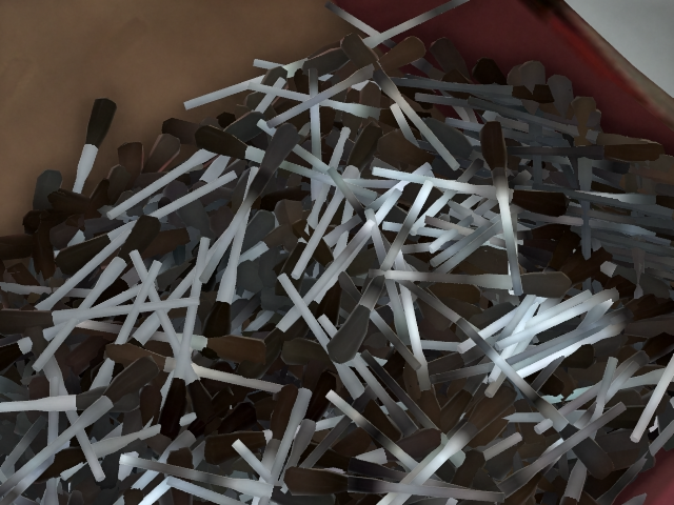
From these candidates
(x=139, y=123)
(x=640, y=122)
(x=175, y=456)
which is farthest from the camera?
(x=139, y=123)

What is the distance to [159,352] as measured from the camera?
0.440 meters

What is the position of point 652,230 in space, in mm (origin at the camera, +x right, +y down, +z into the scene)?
(90, -6, 447)

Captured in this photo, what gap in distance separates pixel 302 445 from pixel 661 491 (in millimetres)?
96

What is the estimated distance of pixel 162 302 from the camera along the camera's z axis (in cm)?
43.6

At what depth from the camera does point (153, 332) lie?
0.438 metres

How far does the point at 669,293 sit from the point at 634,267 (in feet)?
0.040

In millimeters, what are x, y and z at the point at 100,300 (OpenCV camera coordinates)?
(-67, 14, 445)

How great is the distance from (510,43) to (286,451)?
0.141m

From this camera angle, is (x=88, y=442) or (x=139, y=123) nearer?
(x=88, y=442)

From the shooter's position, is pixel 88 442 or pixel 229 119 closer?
pixel 88 442

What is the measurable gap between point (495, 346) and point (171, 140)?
11.7cm

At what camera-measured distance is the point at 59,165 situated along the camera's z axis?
47.6 centimetres

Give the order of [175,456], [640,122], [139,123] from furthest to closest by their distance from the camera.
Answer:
1. [139,123]
2. [640,122]
3. [175,456]

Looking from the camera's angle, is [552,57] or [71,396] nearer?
[71,396]

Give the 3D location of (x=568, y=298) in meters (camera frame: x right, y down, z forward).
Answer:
(0.068, 0.013, 0.461)

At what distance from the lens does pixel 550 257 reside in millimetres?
453

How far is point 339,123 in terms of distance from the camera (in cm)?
48.0

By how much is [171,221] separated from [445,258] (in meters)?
0.082

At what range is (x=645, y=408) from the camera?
43.3cm

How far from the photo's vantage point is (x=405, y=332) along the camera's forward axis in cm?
44.0

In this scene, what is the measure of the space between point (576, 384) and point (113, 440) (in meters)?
0.130

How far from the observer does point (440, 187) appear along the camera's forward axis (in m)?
0.461
